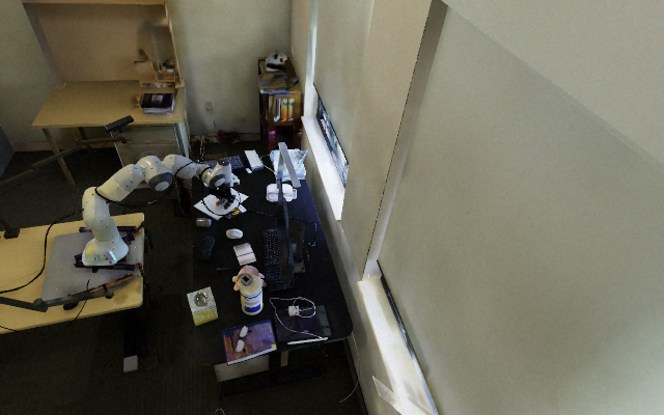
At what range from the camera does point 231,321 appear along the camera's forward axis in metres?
2.005

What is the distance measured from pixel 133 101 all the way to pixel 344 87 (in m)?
2.071

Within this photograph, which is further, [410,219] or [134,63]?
[134,63]

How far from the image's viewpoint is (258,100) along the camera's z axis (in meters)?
4.118

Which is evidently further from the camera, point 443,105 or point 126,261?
point 126,261

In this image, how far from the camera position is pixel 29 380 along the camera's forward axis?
2381 millimetres

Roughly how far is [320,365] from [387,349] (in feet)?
2.707

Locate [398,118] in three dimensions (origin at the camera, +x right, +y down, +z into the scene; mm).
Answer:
(261, -345, 1531)

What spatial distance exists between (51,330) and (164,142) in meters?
1.636

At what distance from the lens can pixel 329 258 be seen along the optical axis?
236.3 centimetres

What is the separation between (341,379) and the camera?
257.4 cm

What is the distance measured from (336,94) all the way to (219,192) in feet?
3.199

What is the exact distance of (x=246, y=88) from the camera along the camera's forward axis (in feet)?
13.125

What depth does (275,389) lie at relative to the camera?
2.485 metres

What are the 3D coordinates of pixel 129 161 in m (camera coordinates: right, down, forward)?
(-1.775, -0.404, 3.442)

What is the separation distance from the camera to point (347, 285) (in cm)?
253.2

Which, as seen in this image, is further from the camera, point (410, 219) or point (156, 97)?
point (156, 97)
